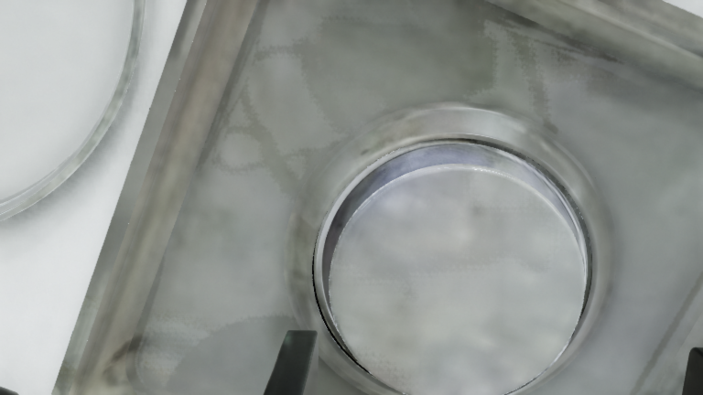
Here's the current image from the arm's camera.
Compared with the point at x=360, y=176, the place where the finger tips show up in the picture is lower.
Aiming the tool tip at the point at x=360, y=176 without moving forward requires 3 centimetres left and 3 centimetres up.
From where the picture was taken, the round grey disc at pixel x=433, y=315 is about 20 centimetres away.
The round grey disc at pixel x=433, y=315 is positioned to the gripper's left.
